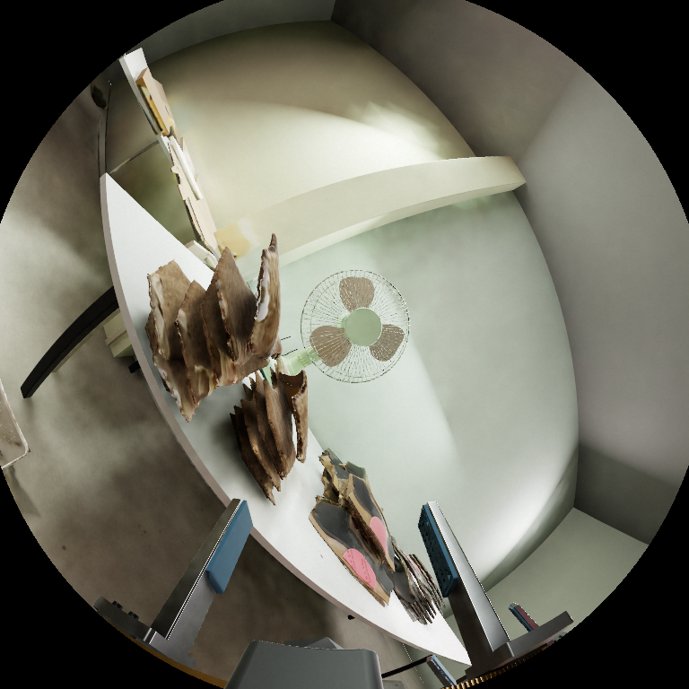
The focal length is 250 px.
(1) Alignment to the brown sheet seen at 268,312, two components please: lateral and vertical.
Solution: 62 millimetres left / 114 millimetres up
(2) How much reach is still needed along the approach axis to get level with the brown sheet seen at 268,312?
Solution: 114 millimetres
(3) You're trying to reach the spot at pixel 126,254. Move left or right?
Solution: Left
